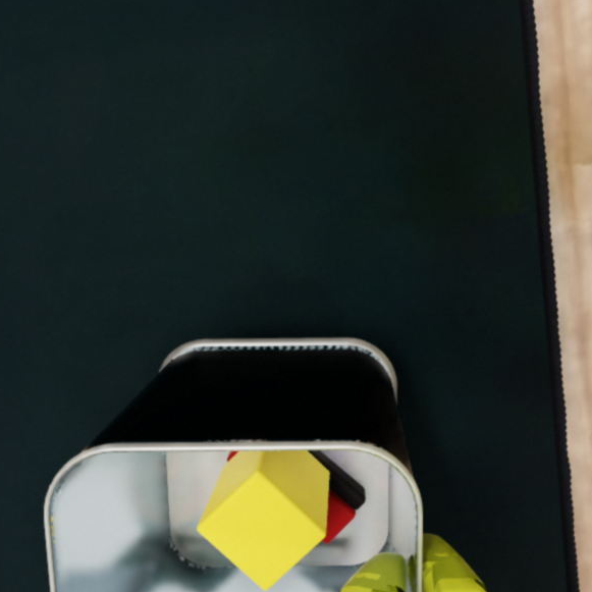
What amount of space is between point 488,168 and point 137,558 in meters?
0.135

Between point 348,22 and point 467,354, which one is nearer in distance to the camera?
point 348,22

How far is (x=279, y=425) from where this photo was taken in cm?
7.6

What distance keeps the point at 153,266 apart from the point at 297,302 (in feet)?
0.154

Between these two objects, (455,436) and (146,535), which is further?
(455,436)

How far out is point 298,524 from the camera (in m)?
0.090

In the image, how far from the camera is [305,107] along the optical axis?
0.363 feet

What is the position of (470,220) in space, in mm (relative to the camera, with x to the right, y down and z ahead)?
(55, -25, 115)

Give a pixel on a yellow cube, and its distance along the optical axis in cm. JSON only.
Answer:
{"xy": [262, 535], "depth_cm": 9.2}

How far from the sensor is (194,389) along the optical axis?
3.54 inches

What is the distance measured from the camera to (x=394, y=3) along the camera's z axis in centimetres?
9.8

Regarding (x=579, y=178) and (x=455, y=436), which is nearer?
(x=579, y=178)

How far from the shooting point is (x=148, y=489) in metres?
0.113

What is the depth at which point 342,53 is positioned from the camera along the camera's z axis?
104 millimetres

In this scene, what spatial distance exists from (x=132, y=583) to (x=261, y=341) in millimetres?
58

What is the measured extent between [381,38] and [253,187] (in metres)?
0.060

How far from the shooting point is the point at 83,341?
144 mm

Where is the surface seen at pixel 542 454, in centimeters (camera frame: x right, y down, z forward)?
(8.4, 5.0, 13.6)
